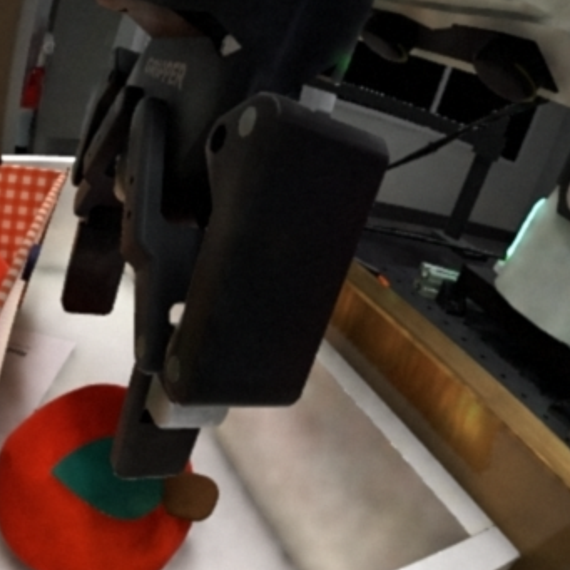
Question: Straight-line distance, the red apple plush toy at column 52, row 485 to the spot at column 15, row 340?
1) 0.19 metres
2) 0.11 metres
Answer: 1)

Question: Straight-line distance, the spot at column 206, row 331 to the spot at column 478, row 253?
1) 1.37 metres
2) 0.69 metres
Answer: 2)

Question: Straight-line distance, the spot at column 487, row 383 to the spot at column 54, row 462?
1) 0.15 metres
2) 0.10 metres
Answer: 1)

